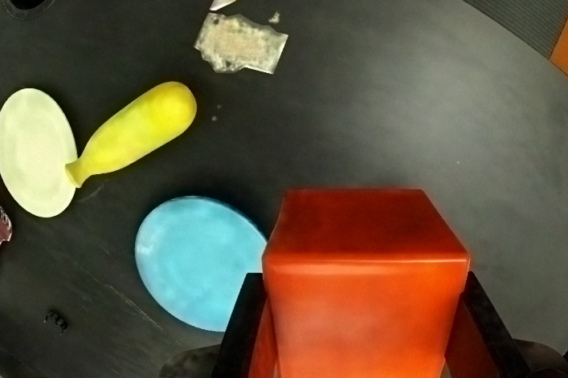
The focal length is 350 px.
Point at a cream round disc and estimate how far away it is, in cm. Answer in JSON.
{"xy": [39, 176], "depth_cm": 19.9}
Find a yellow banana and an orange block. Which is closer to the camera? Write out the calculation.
Yellow banana: pixel (109, 155), depth ~ 16.7 cm
Orange block: pixel (353, 321), depth ~ 8.2 cm
Compare the depths: 8.2 < 16.7
Closer: orange block
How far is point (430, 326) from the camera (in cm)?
8.2
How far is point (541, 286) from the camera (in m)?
0.231
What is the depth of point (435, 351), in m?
0.085
